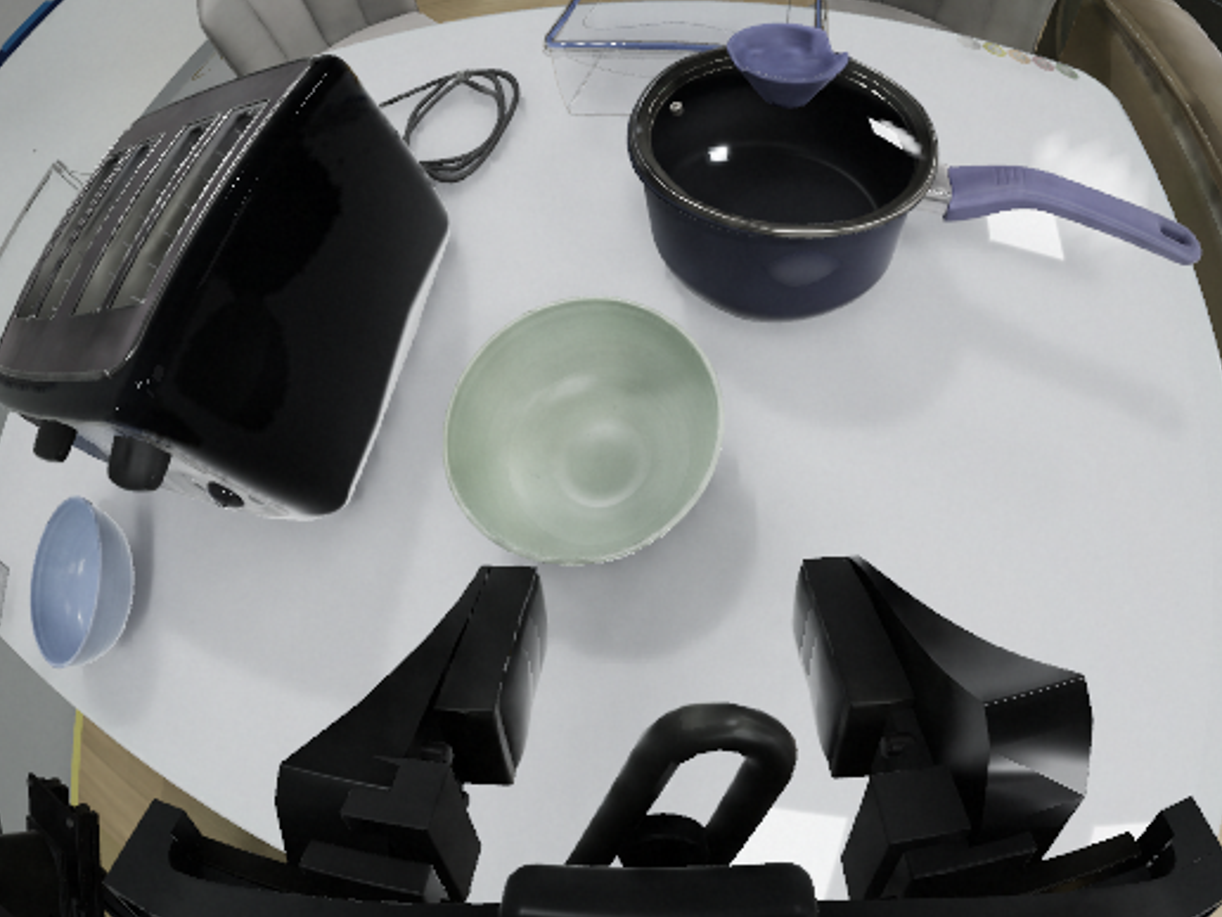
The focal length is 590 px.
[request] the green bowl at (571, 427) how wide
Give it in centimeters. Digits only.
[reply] 13.2
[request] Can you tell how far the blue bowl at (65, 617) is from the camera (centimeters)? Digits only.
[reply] 31.6
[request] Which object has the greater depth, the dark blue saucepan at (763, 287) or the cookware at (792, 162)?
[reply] dark blue saucepan
